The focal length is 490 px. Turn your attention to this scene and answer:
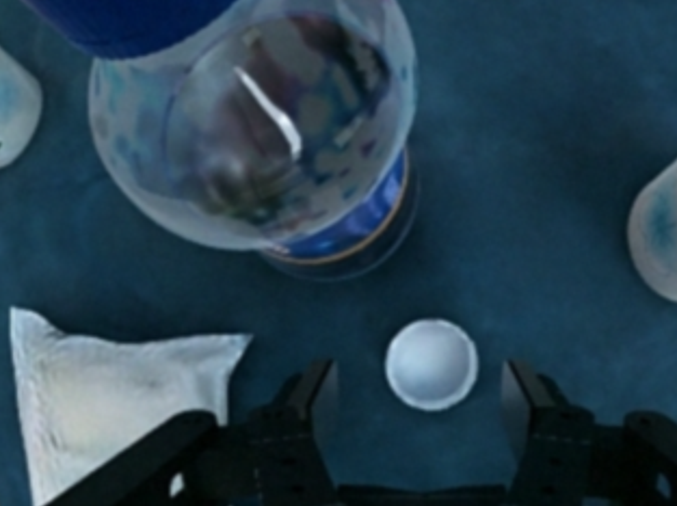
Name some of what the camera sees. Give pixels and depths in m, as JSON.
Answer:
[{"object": "white bottle cap", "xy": [416, 353], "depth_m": 0.174}]

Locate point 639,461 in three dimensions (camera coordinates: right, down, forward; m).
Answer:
(0.065, 0.047, 0.088)

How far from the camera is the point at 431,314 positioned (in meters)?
0.18

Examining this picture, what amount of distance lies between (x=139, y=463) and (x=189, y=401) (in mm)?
75

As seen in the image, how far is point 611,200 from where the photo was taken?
6.75 inches

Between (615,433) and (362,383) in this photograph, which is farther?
(362,383)

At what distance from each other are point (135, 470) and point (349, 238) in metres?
0.08

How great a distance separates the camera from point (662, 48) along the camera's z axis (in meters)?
0.17

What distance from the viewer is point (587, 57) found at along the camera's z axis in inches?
7.07

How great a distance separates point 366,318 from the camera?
181 millimetres

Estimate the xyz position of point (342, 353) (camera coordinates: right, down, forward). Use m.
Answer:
(0.001, 0.037, 0.180)

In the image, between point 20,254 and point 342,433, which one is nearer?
point 342,433

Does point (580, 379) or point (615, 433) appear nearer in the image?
point (615, 433)

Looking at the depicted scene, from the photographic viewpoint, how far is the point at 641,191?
0.17m

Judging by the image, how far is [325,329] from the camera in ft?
0.60

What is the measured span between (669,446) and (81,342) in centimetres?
19.5

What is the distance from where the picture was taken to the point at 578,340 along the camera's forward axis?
0.17 meters

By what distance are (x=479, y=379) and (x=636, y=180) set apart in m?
0.10
